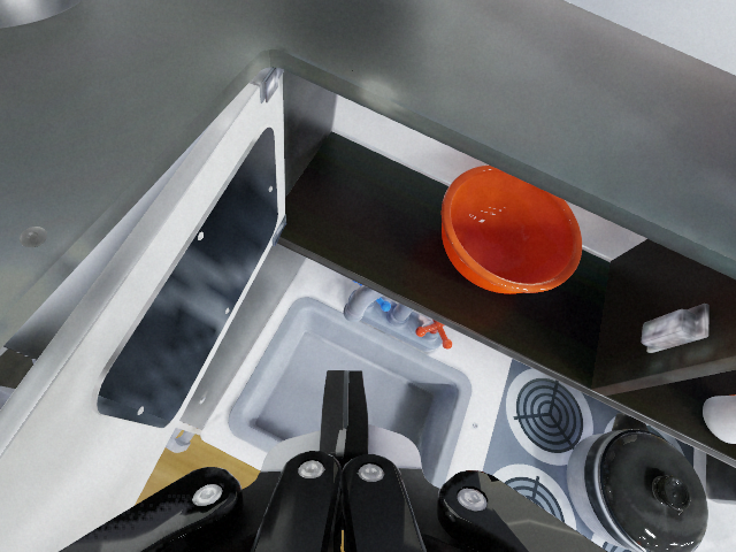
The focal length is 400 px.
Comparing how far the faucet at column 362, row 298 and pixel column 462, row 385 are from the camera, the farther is pixel column 462, row 385.
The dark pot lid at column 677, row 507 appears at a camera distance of 402 mm.
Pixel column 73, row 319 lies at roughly 123 mm from the camera.
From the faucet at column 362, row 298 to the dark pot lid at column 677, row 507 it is 374 mm.
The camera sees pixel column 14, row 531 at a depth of 124 mm.
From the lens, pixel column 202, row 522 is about 66 mm away.
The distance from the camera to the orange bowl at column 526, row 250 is 339 mm.
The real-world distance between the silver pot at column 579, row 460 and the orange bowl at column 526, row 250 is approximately 291 mm.
